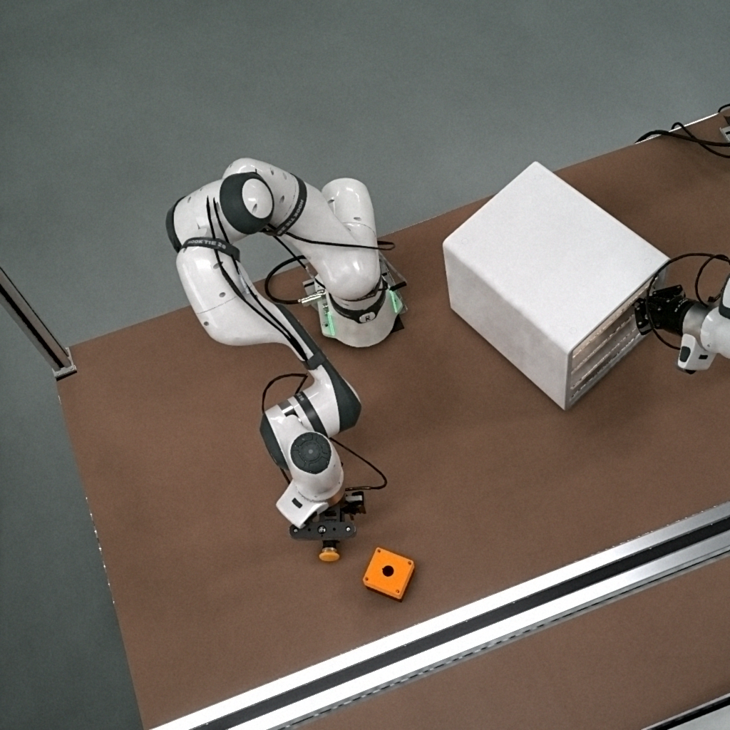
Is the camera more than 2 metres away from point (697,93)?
yes
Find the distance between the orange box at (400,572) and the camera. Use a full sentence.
The orange box at (400,572) sits 2.20 metres from the camera.
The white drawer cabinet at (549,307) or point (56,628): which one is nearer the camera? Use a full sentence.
Out of the white drawer cabinet at (549,307) and point (56,628), closest to the camera is the white drawer cabinet at (549,307).
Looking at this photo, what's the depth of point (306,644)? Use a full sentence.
Along the camera's viewing axis, point (306,644) is 2.22 metres out.
